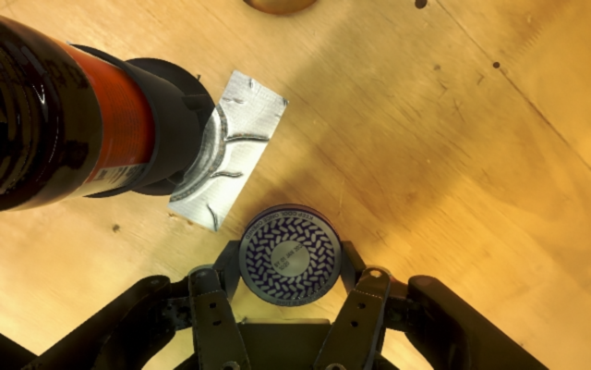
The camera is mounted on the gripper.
How much more depth does the spot at <423, 54> have than the black holder located at <185, 119>? Report lengths in mm.
29 millimeters
Find the distance between the spot at <368, 92> and the camera. Report lengths in mm.
192 millimeters
What's the front-to-back distance from the spot at <321, 355> to the spot at <572, 154>, relative to the camera? Report lengths in mm.
144 millimeters
